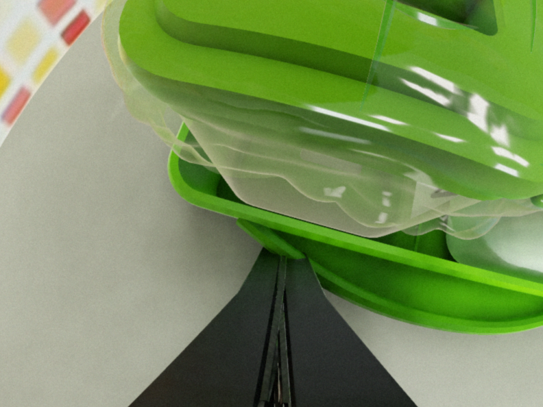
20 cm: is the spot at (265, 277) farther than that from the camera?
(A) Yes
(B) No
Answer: B
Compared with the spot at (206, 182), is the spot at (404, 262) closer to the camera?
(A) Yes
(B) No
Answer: A
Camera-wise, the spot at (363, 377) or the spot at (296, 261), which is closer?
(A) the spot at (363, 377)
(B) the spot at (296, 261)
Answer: A
